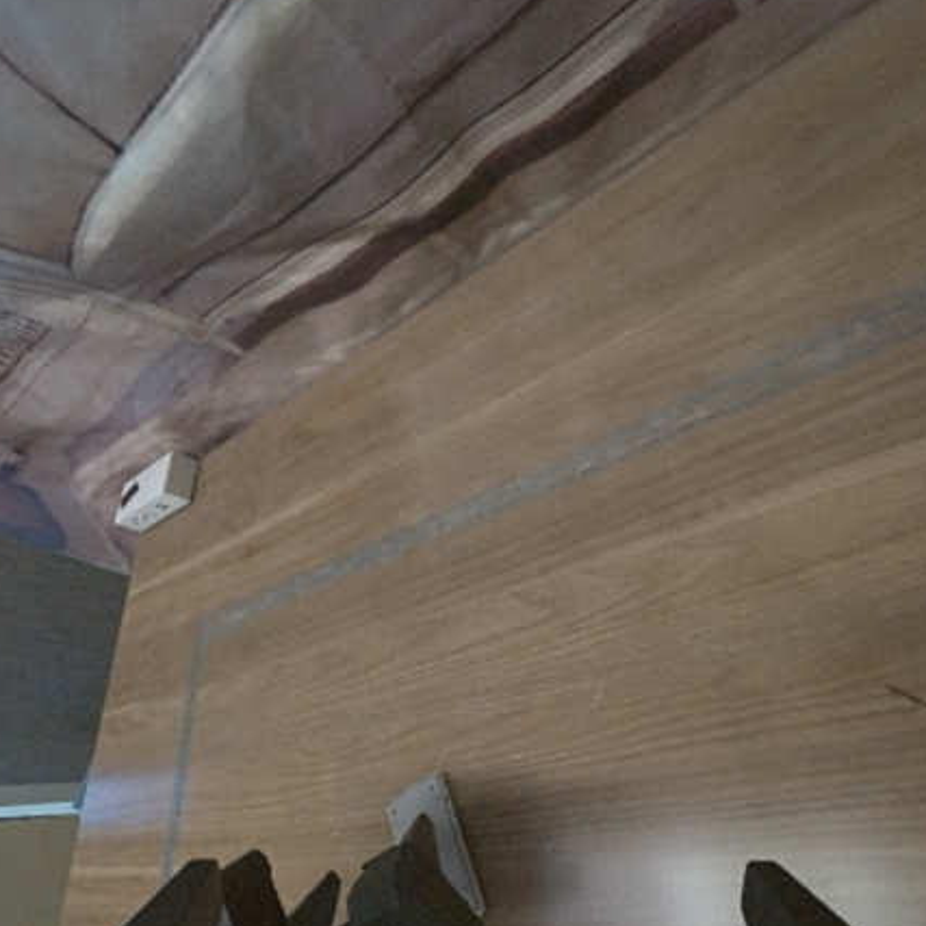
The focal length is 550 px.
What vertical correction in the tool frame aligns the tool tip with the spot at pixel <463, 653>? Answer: down by 0.161 m
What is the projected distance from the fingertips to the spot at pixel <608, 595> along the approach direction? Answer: 0.280 m
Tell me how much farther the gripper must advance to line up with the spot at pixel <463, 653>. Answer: 0.319 m
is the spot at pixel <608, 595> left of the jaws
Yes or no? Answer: no
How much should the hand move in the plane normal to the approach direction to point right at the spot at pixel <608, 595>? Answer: right by 0.103 m / down by 0.091 m
